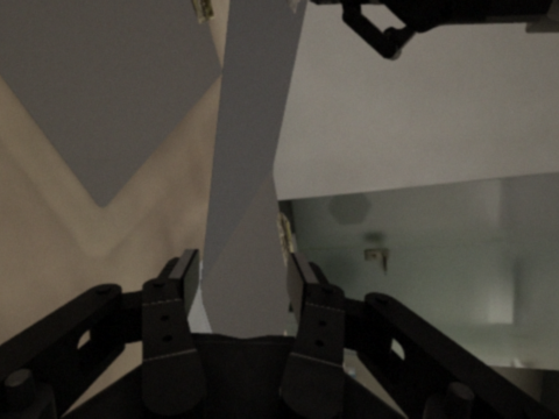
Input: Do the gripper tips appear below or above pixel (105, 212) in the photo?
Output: Below
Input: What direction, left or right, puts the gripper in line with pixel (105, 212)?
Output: Left
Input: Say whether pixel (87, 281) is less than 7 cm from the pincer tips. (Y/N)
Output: N
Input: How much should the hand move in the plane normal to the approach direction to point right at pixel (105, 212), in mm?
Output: 94 mm to the left and 20 mm up
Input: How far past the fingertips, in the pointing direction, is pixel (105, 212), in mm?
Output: 49 mm
